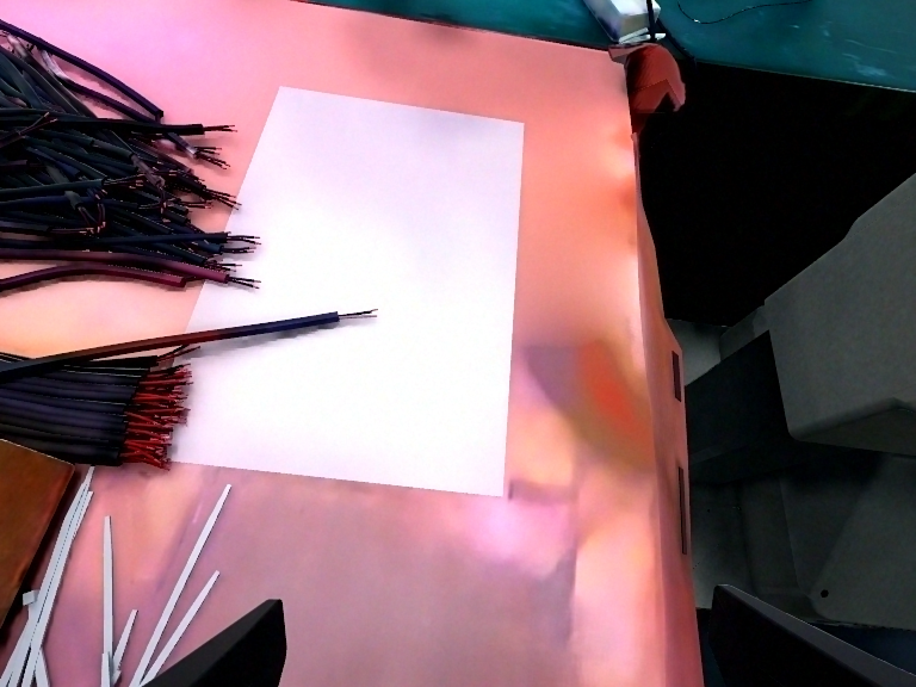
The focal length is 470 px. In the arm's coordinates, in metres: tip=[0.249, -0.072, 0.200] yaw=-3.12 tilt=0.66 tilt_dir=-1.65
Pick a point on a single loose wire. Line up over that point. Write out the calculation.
Single loose wire: pixel (67, 357)
Spot straight below the gripper: (451, 583)
Offset right in the picture: about -0.204 m
Offset up in the picture: about 0.108 m
Picture right, in the arm's axes = (cos(yaw), sin(yaw)) = (cos(-3.12), sin(-3.12)) = (-1.000, -0.022)
Picture up, in the arm's axes = (-sin(yaw), cos(yaw)) = (0.022, -1.000)
Move = offset right * picture right + offset up * picture up = -0.204 * (-1.000, -0.022) + 0.108 * (0.022, -1.000) = (0.206, -0.104) m
Target = tip + move = (0.249, -0.072) + (0.206, -0.104) = (0.455, -0.176) m
Distance to move = sqrt(0.206^2 + (-0.104)^2) = 0.231 m
Lined up to begin with (within 0.02 m)? 0.231 >= 0.02, so no
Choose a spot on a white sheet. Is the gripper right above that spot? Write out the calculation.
White sheet: pixel (431, 271)
Spot straight below the gripper: (451, 583)
Offset right in the picture: about -0.014 m
Offset up in the picture: about 0.188 m
Picture right, in the arm's axes = (cos(yaw), sin(yaw)) = (cos(-3.12), sin(-3.12)) = (-1.000, -0.022)
Picture up, in the arm's axes = (-sin(yaw), cos(yaw)) = (0.022, -1.000)
Move = offset right * picture right + offset up * picture up = -0.014 * (-1.000, -0.022) + 0.188 * (0.022, -1.000) = (0.018, -0.188) m
Target = tip + move = (0.249, -0.072) + (0.018, -0.188) = (0.267, -0.260) m
Distance to move = sqrt(0.018^2 + (-0.188)^2) = 0.189 m
Lined up (within 0.02 m)? 0.189 >= 0.02, so no
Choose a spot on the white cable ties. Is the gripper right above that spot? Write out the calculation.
White cable ties: pixel (31, 638)
Spot straight below the gripper: (451, 583)
Offset right in the picture: about -0.192 m
Offset up in the picture: about -0.021 m
Picture right, in the arm's axes = (cos(yaw), sin(yaw)) = (cos(-3.12), sin(-3.12)) = (-1.000, -0.022)
Picture up, in the arm's axes = (-sin(yaw), cos(yaw)) = (0.022, -1.000)
Move = offset right * picture right + offset up * picture up = -0.192 * (-1.000, -0.022) + (-0.021) * (0.022, -1.000) = (0.192, 0.025) m
Target = tip + move = (0.249, -0.072) + (0.192, 0.025) = (0.441, -0.047) m
Distance to move = sqrt(0.192^2 + 0.025^2) = 0.194 m
Lined up (within 0.02 m)? 0.194 >= 0.02, so no
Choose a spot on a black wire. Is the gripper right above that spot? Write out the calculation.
Black wire: pixel (96, 97)
Spot straight below the gripper: (451, 583)
Offset right in the picture: about -0.263 m
Offset up in the picture: about 0.321 m
Picture right, in the arm's axes = (cos(yaw), sin(yaw)) = (cos(-3.12), sin(-3.12)) = (-1.000, -0.022)
Picture up, in the arm's axes = (-sin(yaw), cos(yaw)) = (0.022, -1.000)
Move = offset right * picture right + offset up * picture up = -0.263 * (-1.000, -0.022) + 0.321 * (0.022, -1.000) = (0.270, -0.315) m
Target = tip + move = (0.249, -0.072) + (0.270, -0.315) = (0.519, -0.387) m
Distance to move = sqrt(0.270^2 + (-0.315)^2) = 0.415 m
Lined up (within 0.02 m)? 0.415 >= 0.02, so no
